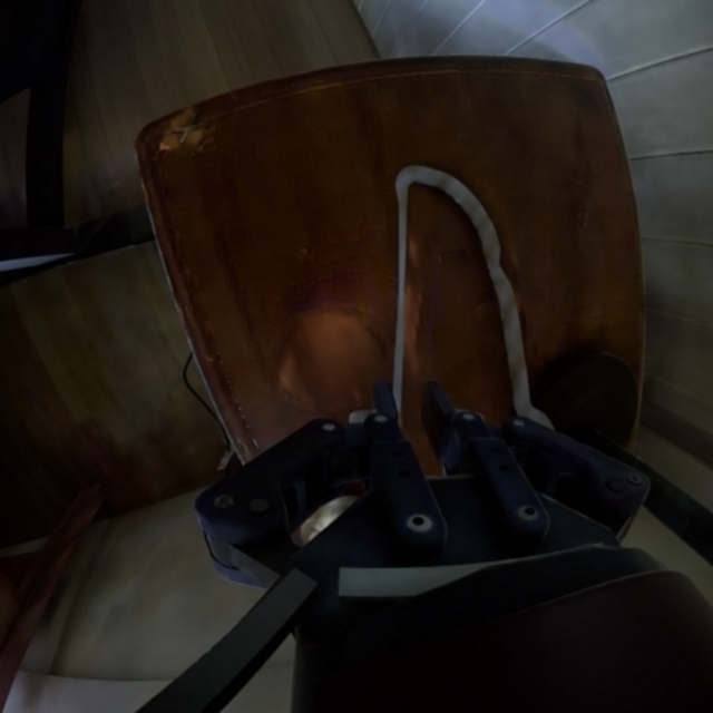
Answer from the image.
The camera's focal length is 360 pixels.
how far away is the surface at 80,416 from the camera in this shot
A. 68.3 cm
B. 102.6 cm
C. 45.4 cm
A
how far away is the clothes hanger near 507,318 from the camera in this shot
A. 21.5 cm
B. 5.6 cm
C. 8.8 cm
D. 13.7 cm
A
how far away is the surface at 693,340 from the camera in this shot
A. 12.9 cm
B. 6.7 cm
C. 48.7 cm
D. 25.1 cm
D
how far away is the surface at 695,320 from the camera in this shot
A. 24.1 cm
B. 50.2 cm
A
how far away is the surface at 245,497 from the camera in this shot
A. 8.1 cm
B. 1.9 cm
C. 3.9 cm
A
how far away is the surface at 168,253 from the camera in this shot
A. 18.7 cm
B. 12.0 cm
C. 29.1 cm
A
